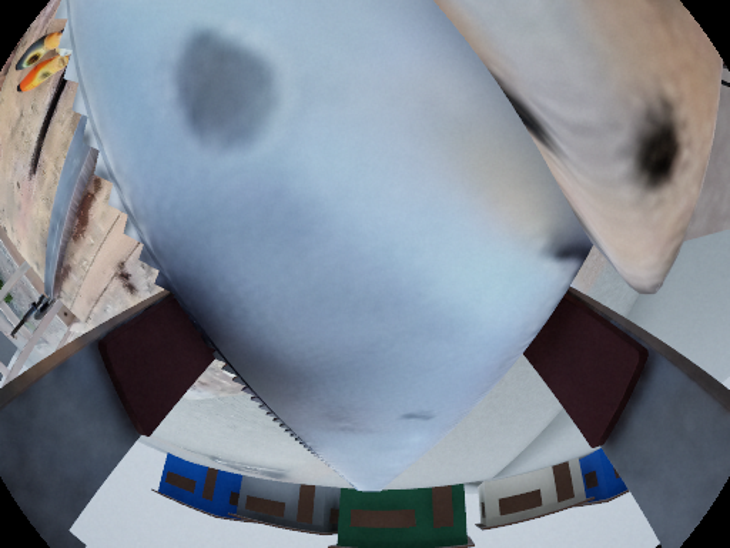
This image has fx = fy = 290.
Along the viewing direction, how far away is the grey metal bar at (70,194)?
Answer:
Roughly 21.5cm
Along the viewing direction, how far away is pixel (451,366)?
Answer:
Roughly 6.9cm
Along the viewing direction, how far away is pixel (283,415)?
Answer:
Roughly 10.2cm
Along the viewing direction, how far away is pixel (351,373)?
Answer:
Roughly 7.3cm
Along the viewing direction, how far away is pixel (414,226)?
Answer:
Roughly 4.3cm
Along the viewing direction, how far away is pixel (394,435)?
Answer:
Roughly 10.9cm
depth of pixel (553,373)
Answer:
Roughly 5.8cm
